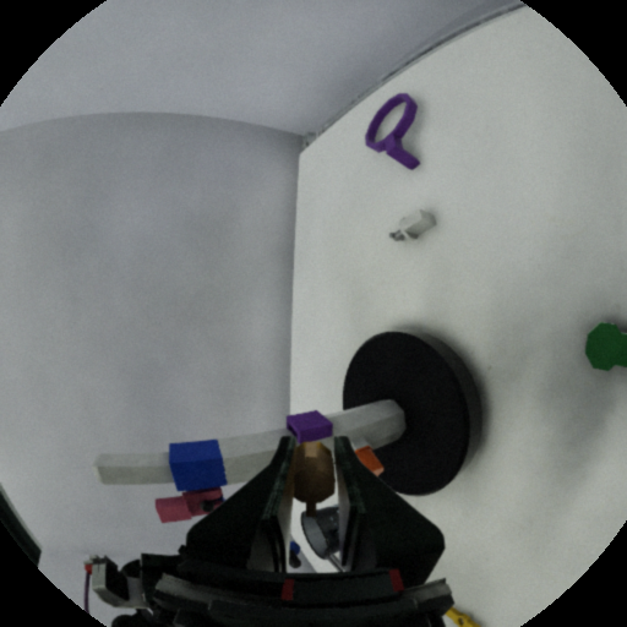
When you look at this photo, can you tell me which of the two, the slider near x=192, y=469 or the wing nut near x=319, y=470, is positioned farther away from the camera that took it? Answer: slider
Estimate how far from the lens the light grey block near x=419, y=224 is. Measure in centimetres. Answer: 23.3
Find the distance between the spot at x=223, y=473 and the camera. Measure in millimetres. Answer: 158
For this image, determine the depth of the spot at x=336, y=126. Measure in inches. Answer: 15.3
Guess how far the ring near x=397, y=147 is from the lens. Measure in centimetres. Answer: 22.6
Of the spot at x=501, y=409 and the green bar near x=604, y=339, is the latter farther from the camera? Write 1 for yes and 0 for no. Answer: 0
